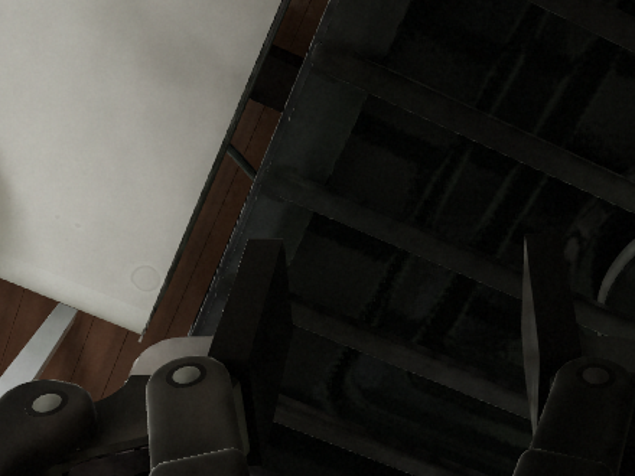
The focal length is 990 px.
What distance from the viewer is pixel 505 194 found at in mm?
388

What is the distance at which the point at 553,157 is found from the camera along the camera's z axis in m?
0.324

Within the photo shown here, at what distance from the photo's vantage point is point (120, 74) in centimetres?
37.4

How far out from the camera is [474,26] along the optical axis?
0.341 metres

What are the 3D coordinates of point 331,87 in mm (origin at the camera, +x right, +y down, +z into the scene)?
(5, -50, 328)

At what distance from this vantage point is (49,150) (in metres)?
0.397

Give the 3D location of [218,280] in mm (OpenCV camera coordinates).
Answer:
(-36, 16, 377)

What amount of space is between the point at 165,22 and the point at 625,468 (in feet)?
0.867

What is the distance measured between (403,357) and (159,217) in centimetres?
11.2

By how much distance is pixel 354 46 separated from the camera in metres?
0.319

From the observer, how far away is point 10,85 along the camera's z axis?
0.385m

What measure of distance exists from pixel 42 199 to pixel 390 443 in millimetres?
170

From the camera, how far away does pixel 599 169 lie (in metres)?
0.324

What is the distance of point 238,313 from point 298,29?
119.2 centimetres
